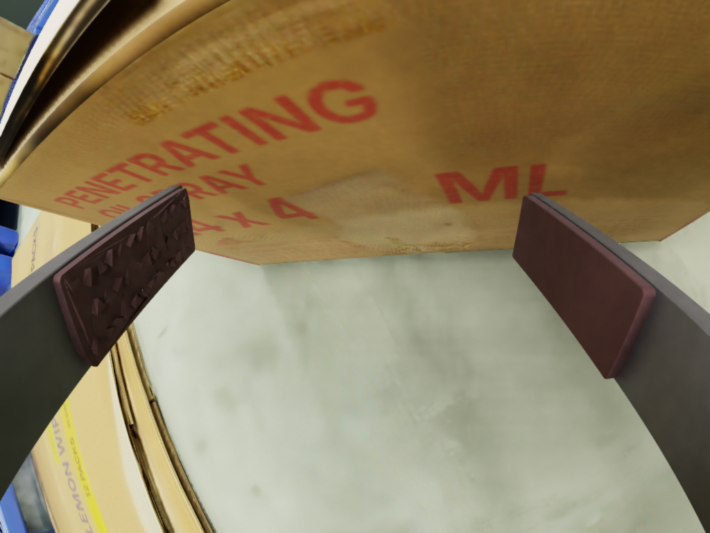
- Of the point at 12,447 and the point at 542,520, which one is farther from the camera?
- The point at 542,520.
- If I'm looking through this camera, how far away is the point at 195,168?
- 10.0cm.
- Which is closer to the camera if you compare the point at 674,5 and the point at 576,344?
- The point at 674,5.
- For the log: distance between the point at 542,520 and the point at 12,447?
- 26.4cm.
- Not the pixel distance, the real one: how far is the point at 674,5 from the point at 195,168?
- 11.9cm.
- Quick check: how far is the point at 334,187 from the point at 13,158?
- 11.3cm.
